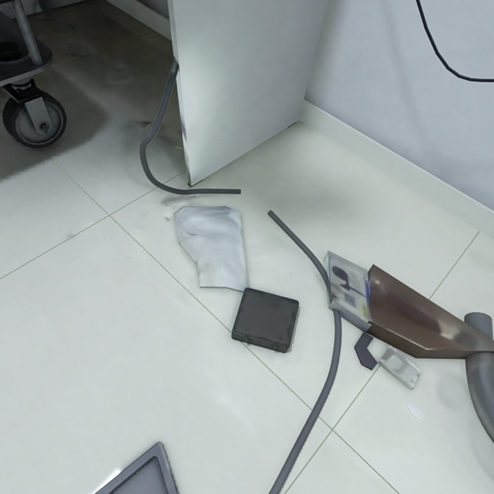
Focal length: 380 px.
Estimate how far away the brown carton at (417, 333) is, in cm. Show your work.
Actual size: about 12.9 cm
Edge pixels: (405, 353), (436, 304)
Apparent size = sqrt((436 - 405)^2 + (353 - 304)^2) = 58 px
Distance from the camera = focal length * actual size / apparent size = 380 * 12.9 / 58 = 84.5 cm
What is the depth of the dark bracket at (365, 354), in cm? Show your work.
Actual size: about 7.5 cm
Edge pixels: (362, 333), (367, 368)
Apparent size = sqrt((367 - 362)^2 + (368 - 333)^2) = 35 px
Distance from the camera = focal length * actual size / apparent size = 380 * 7.5 / 35 = 81.4 cm
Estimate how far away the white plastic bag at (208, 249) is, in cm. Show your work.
Actual size: about 13.8 cm
Edge pixels: (186, 253), (244, 245)
Apparent size = sqrt((244 - 186)^2 + (253 - 245)^2) = 59 px
Distance from the camera = focal length * actual size / apparent size = 380 * 13.8 / 59 = 88.9 cm
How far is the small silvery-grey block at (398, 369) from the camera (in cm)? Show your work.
Actual size: about 4.6 cm
Edge pixels: (393, 376), (407, 359)
Apparent size = sqrt((407 - 393)^2 + (376 - 359)^2) = 22 px
Distance from the camera = focal length * actual size / apparent size = 380 * 4.6 / 22 = 79.5 cm
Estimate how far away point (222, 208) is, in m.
0.966
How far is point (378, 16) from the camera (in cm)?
92.2
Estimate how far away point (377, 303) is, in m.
0.812
